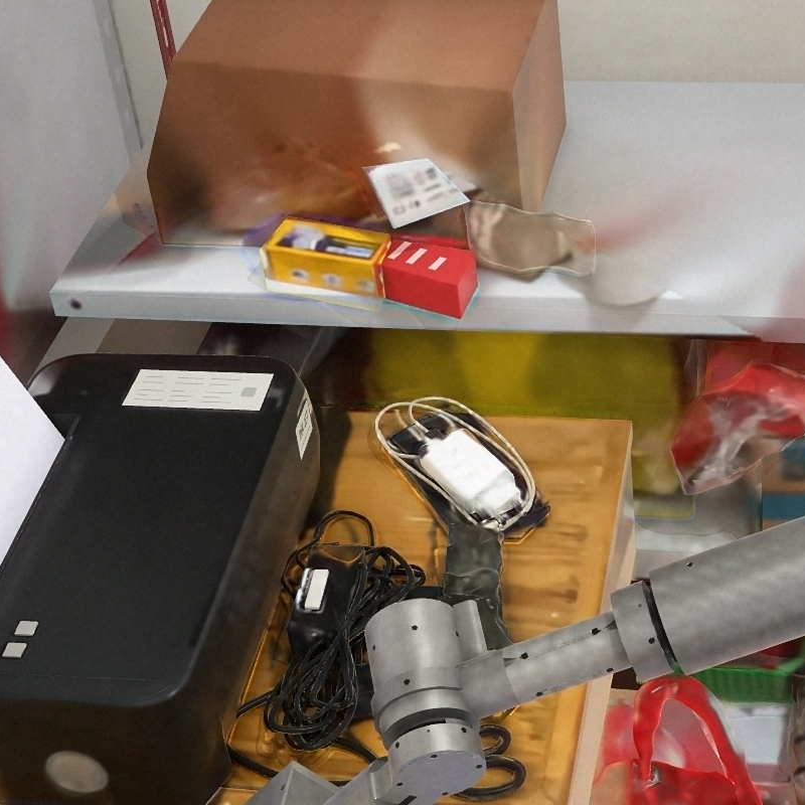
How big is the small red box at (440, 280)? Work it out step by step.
True size ~ 8.0 cm
Endpoints: (383, 272), (476, 286)
Apparent size = sqrt((476 - 383)**2 + (286 - 272)**2) = 94 px
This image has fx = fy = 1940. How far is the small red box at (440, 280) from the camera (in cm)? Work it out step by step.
Distance = focal length * true size / apparent size = 1940 * 8.0 / 94 = 165.1 cm
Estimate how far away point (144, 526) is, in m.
1.396
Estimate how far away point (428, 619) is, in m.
1.062
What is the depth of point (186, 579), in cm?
134.6
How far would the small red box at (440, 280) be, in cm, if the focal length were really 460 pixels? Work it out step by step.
Distance = focal length * true size / apparent size = 460 * 8.0 / 94 = 39.1 cm
